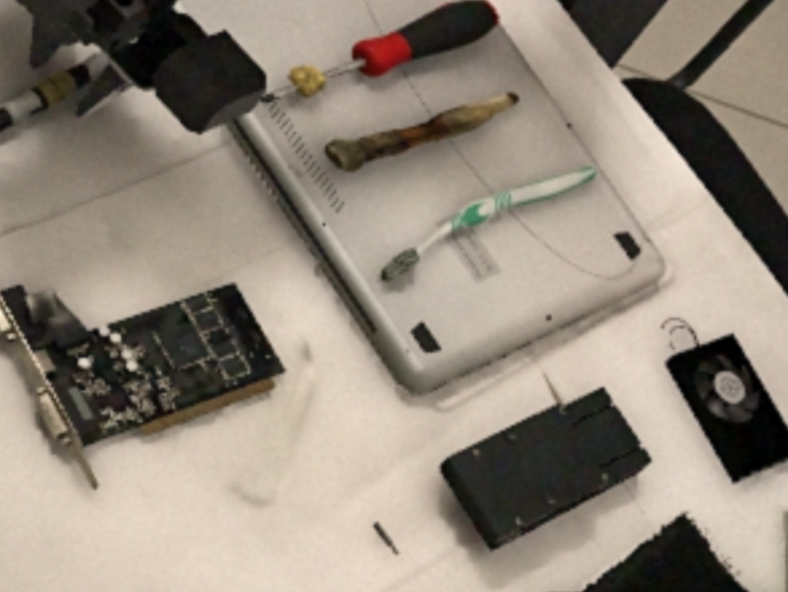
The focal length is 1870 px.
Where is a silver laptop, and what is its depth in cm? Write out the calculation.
Location: (574, 248)
Opposite edges: (366, 75), (541, 338)
Apparent size = √((541 - 366)² + (338 - 75)²) = 316 px
Physical size ≈ 20.3 cm
Depth = focal length × physical size / apparent size = 1870 × 20.3 / 316 = 120.1 cm
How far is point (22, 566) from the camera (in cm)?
97.3
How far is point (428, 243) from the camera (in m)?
1.148
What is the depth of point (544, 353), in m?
1.183
